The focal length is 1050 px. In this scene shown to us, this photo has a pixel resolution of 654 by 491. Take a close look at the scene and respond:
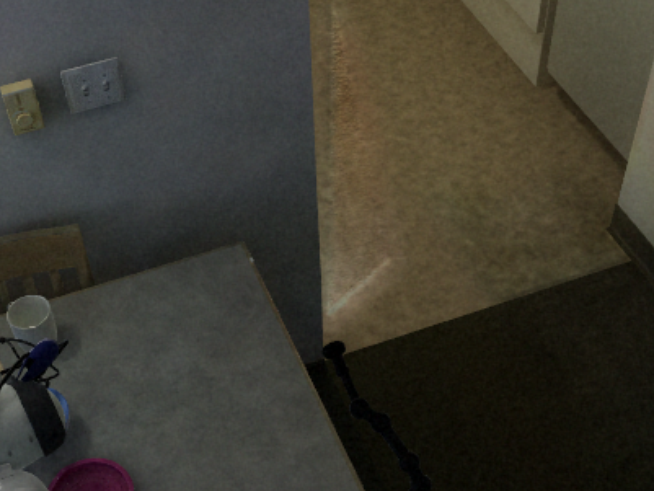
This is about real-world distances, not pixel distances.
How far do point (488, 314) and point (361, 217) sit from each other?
579mm

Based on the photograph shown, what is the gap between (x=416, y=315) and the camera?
332.5cm

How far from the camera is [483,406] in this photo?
10.124 ft

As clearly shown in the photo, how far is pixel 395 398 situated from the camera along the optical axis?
10.204ft

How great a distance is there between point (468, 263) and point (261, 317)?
4.163 ft

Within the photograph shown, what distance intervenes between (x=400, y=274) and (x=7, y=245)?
1460 millimetres

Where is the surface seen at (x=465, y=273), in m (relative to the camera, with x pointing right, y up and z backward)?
(0.447, -0.090, -3.440)

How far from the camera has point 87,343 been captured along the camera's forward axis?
7.608ft

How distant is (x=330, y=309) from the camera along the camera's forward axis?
335.0cm

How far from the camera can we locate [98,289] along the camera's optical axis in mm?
2426

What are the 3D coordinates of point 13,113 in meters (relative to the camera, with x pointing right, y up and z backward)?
(-0.646, 0.273, -2.136)

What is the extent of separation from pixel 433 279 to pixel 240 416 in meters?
1.371

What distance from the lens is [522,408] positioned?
10.104 feet

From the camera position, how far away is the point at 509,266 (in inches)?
136.03

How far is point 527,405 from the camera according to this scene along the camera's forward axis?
3.087m

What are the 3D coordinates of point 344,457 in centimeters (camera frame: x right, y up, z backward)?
(3.5, -42.5, -211.0)

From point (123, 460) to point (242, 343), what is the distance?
14.72 inches
